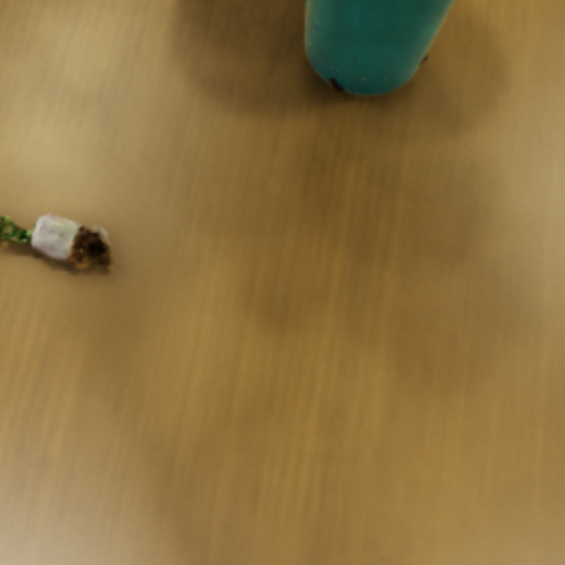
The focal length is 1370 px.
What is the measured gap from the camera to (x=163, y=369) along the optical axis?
2.029 ft

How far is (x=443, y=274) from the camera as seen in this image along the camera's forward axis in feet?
2.167

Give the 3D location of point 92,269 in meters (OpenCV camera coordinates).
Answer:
(-0.089, -0.006, 0.638)

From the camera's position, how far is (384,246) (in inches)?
26.13

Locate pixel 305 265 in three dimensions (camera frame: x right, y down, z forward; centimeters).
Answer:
(1.1, -0.8, 65.3)

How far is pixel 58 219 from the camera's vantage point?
631mm

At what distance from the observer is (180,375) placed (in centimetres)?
61.8

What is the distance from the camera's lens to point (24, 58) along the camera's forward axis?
0.690 meters

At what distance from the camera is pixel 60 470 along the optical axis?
23.21 inches

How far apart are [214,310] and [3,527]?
0.140 meters

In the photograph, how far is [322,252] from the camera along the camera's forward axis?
658mm

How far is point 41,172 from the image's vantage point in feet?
2.164

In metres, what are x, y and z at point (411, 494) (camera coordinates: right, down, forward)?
(0.056, 0.093, 0.606)

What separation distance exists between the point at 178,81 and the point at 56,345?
0.527ft
